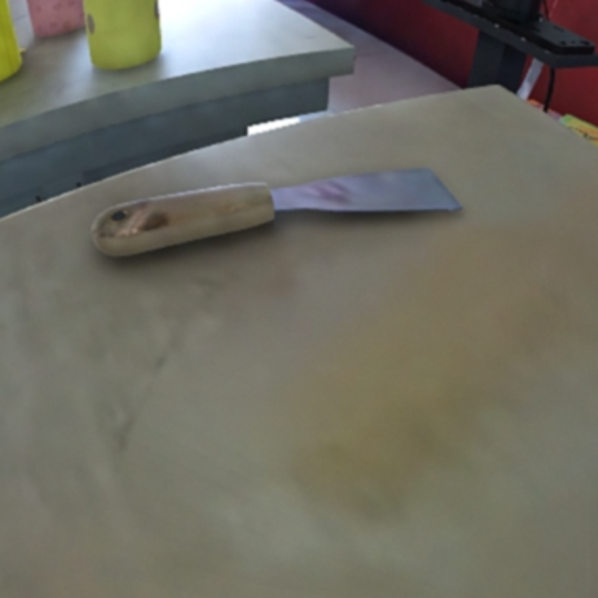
closest to cam between the surface at (135, 140) and the metal scraper at (132, 220)? Tell me briefly. Answer: the metal scraper at (132, 220)
How much distance lies between the pale yellow cup at (117, 19) and the surface at (98, 133), point to point (cm)? Answer in a sentence. Answer: I'd say 9.4 centimetres.
The surface at (303, 20) vs the surface at (120, 153), which is nearer the lens? Answer in a sentence. Answer: The surface at (120, 153) is closer.
quick q: the pale yellow cup at (117, 19) under 54 centimetres from the cam? Write 1 for yes and 0 for no. Answer: 1
Depth comparison between the surface at (142, 52) and the surface at (98, 238): which is farther? Answer in a sentence. Answer: It would be the surface at (142, 52).
